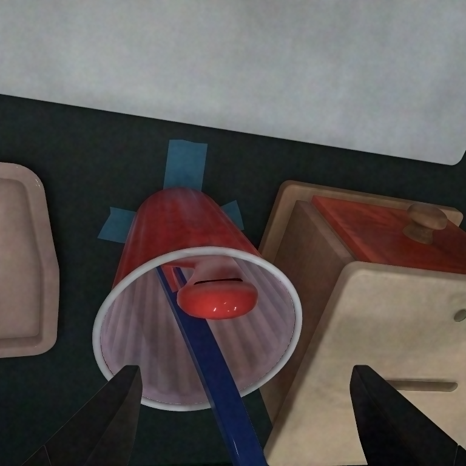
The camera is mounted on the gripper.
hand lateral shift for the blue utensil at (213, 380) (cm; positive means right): -1.3
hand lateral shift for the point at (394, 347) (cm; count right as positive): +8.5
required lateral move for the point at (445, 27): right
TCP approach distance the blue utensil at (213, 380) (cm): 6.2
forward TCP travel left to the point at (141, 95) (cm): 17.4
